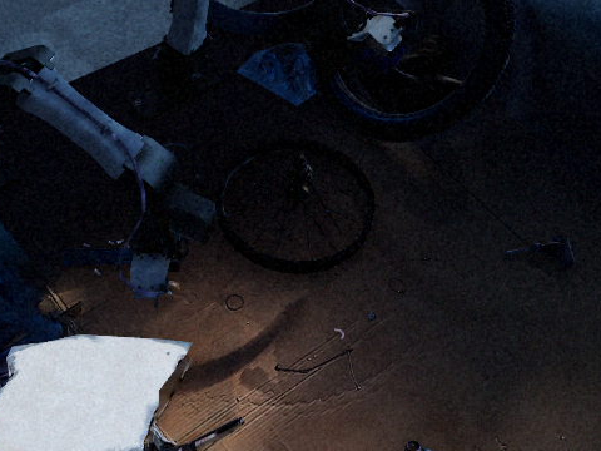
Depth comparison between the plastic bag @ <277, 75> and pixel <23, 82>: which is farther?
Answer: the plastic bag @ <277, 75>
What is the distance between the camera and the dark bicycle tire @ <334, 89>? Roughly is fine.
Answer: ~1.9 meters
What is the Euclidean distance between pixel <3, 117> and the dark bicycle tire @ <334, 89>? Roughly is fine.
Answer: ~0.7 meters
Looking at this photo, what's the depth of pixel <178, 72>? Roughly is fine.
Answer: ~1.8 meters
